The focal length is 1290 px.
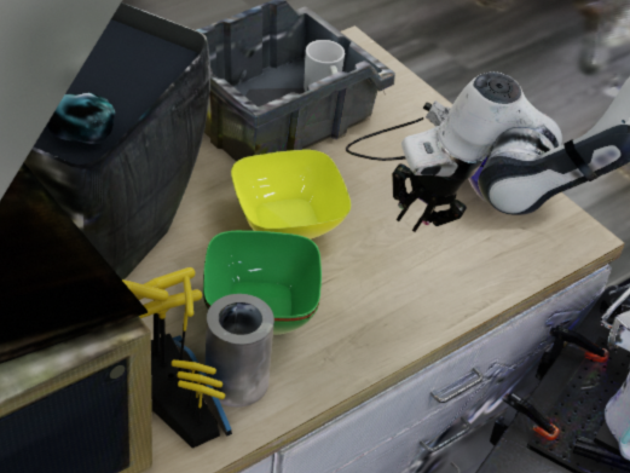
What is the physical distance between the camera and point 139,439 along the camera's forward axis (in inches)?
74.72

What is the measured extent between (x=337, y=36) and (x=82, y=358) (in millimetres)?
1130

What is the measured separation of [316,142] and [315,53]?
0.663ft

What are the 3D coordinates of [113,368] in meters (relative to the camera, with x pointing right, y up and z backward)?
(-0.275, -0.180, -1.745)

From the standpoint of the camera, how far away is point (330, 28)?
263.1cm

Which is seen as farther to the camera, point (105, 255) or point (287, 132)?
point (287, 132)

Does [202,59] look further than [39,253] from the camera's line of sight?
Yes

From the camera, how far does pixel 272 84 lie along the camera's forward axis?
2653mm

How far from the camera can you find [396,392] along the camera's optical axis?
218.9 cm

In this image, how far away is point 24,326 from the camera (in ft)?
5.670

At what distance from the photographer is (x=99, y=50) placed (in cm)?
226.0

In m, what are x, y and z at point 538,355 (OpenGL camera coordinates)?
(0.430, -0.228, -2.478)

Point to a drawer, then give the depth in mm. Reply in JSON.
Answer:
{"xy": [397, 449], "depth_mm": 2335}

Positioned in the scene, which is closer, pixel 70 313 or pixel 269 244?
pixel 70 313

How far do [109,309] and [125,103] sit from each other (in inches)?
20.04

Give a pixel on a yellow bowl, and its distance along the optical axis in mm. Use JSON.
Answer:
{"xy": [283, 186], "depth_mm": 2420}

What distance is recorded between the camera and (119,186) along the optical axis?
6.787 feet

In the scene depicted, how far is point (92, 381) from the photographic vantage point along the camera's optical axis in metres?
1.735

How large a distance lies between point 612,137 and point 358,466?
797 mm
